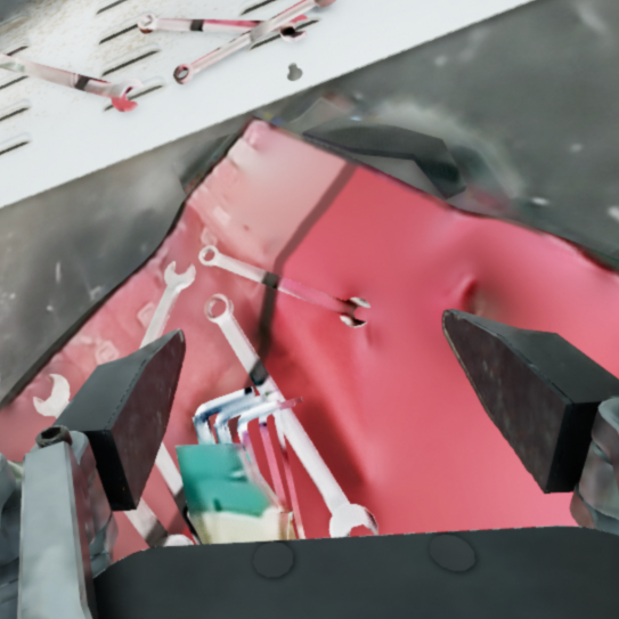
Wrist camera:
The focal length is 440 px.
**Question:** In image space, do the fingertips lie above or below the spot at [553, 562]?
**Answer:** In the frame, the fingertips are above the spot at [553, 562].

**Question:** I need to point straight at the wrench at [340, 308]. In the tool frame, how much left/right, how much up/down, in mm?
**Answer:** It's 28 millimeters to the right and 41 millimeters down in the gripper's frame.

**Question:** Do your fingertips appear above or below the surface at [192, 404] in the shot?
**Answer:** The fingertips appear above the surface at [192, 404] in the shot.

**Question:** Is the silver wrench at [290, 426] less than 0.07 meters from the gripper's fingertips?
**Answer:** No.

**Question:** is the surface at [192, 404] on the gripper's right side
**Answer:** No.

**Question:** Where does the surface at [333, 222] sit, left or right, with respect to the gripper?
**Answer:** I'd say right.

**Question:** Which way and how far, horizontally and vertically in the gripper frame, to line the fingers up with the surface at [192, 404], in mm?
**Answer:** To center the surface at [192, 404] on the tool axis, the gripper moves 62 millimeters to the left and 99 millimeters down.

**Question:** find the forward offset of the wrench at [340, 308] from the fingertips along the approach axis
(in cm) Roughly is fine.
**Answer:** 11 centimeters ahead.

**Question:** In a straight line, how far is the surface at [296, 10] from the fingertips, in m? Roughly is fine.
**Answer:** About 0.31 meters straight-line.

